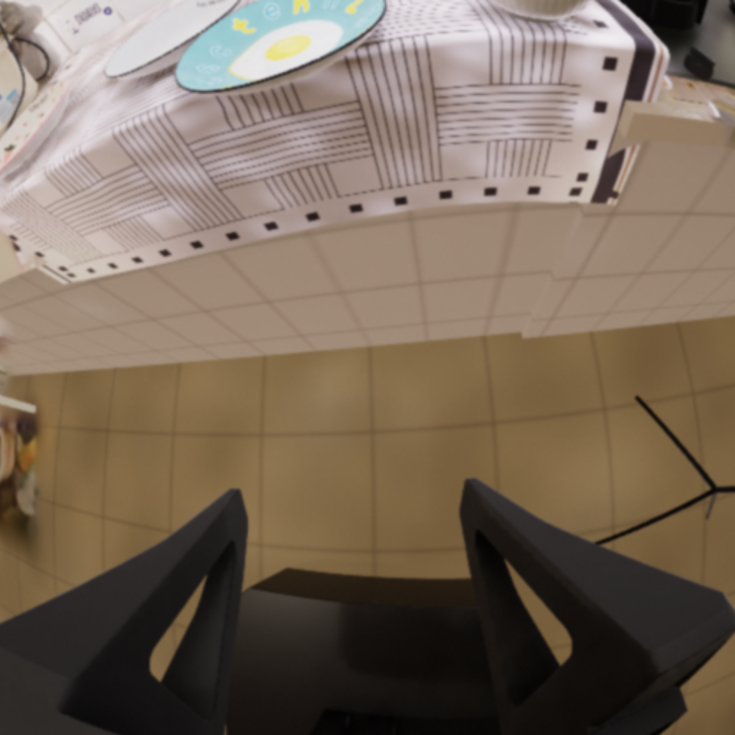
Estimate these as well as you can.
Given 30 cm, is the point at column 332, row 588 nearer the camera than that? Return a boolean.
false
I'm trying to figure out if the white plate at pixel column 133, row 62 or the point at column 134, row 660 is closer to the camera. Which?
Looks like the point at column 134, row 660.
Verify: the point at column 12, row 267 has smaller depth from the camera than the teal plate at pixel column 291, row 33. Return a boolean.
false
